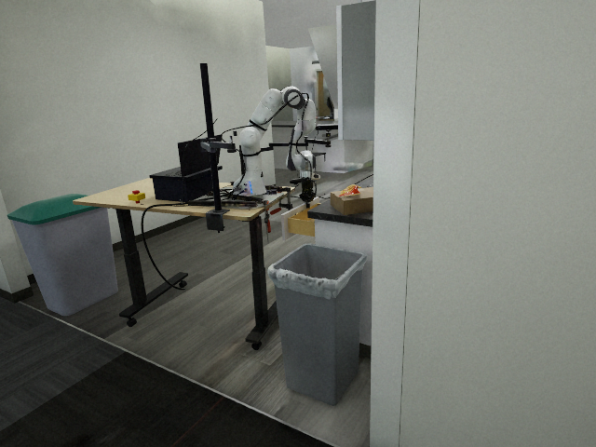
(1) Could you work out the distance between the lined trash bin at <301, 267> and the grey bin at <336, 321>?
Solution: 405 millimetres
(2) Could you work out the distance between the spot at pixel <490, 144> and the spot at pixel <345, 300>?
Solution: 1007 millimetres
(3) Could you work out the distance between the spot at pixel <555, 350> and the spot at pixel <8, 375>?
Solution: 2737 millimetres
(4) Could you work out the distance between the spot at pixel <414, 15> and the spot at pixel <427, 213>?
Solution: 545 millimetres
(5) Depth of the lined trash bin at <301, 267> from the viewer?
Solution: 2029 millimetres
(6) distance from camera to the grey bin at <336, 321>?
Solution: 1721 millimetres
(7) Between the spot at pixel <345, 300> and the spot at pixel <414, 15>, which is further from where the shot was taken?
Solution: the spot at pixel <345, 300>
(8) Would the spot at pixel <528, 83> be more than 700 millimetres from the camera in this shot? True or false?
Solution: true
